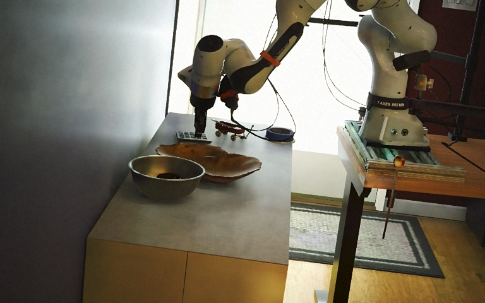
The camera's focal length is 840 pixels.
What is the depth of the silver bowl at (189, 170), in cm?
208.8
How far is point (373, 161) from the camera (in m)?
2.477
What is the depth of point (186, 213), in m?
2.056
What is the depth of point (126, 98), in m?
2.222
